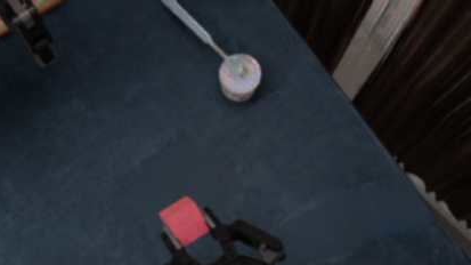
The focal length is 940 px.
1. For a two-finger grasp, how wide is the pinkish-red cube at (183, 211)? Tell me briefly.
Looks like 3.5 centimeters.
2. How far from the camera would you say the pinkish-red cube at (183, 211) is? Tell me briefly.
About 95.6 centimeters.
